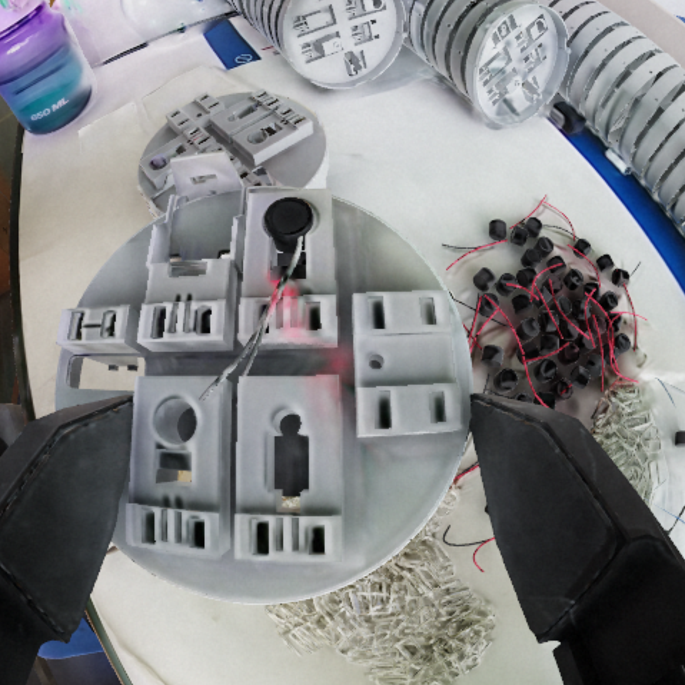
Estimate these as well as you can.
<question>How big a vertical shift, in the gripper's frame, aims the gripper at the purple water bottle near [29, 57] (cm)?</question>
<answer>16.5 cm up.</answer>
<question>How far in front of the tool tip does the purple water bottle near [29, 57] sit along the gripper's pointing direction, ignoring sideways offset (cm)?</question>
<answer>~22.1 cm.</answer>
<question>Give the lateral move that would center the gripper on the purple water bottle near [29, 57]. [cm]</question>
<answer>22.8 cm left.</answer>
